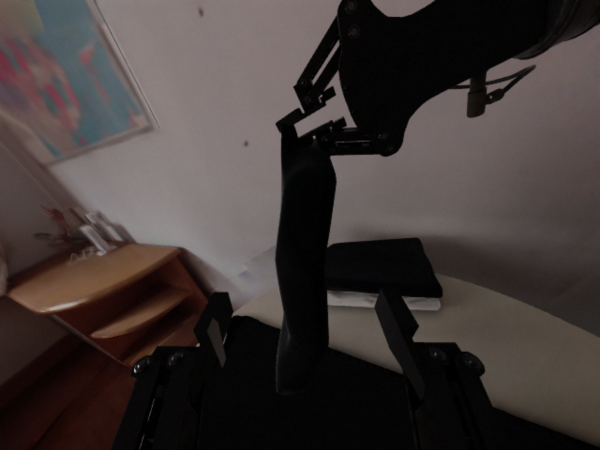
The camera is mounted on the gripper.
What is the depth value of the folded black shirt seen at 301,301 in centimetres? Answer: 14.9
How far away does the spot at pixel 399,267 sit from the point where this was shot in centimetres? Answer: 41.1
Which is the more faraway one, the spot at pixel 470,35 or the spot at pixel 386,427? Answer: spot at pixel 386,427
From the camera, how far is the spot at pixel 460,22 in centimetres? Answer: 9.8
